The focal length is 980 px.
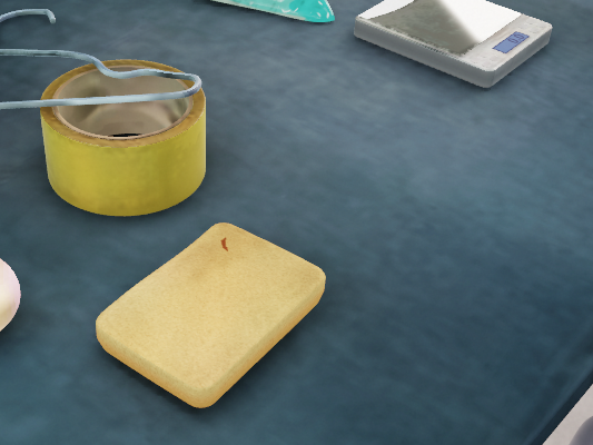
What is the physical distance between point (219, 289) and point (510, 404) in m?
0.161

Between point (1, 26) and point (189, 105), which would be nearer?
point (189, 105)

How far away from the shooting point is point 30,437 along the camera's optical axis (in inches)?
18.52

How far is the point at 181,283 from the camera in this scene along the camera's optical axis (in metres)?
0.519

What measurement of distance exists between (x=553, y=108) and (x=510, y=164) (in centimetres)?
8.7

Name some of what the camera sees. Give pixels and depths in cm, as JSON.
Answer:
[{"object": "digital kitchen scale", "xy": [433, 31], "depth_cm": 77.7}, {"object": "yellow sponge", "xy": [245, 300], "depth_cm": 51.2}, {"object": "light blue clothes hanger", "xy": [86, 57], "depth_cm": 64.3}]

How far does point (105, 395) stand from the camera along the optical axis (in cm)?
49.3

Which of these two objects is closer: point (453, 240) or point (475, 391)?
point (475, 391)

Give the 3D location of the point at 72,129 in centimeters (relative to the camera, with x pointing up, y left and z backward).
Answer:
(5.5, 13.3, -58.2)

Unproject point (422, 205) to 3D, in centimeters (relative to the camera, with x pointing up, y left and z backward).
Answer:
(1.1, -8.1, -63.1)

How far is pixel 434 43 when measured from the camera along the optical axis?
2.498ft

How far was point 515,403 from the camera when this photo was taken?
0.506 metres

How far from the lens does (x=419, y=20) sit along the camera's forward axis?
79.0 cm

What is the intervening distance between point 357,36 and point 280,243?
0.870 feet

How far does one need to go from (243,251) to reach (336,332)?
0.068 meters

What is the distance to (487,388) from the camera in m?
0.513

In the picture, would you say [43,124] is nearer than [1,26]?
Yes

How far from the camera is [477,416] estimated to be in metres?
0.498
